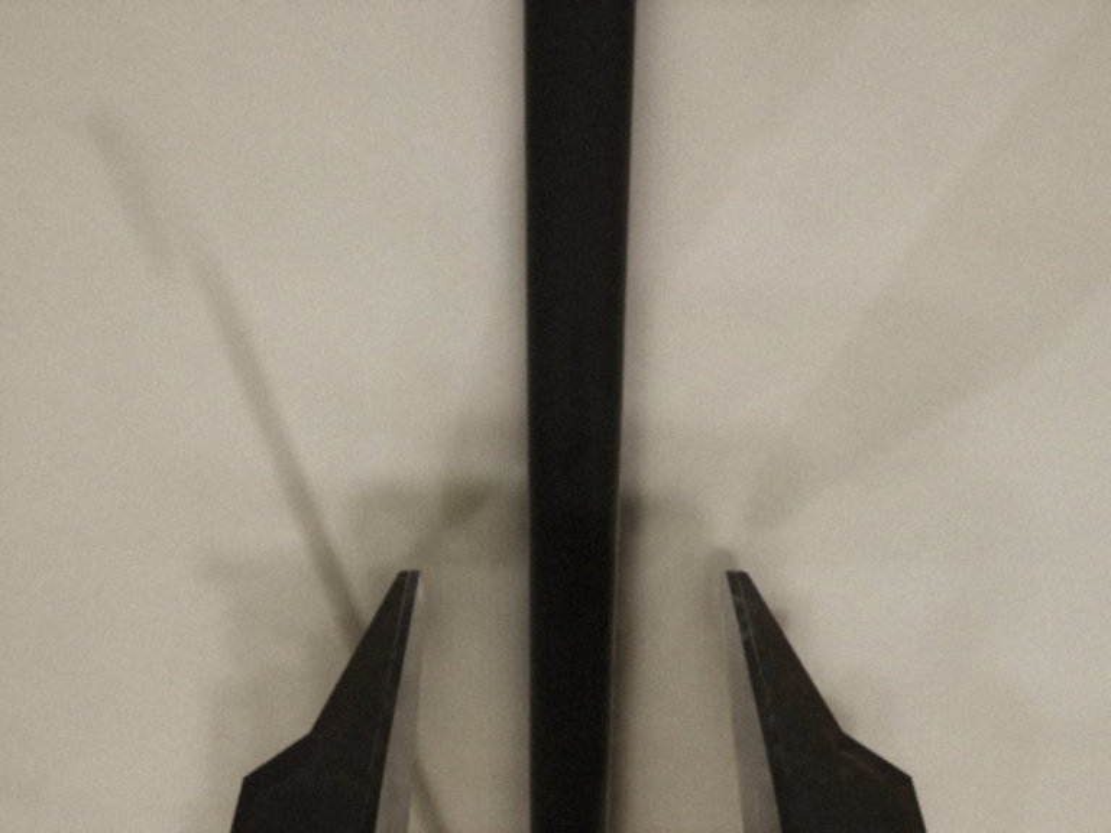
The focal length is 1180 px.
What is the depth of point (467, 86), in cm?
11.8
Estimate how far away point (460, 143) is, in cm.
12.1
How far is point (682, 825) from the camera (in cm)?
16.6
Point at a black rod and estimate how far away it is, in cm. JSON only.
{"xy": [572, 284], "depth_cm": 11.8}
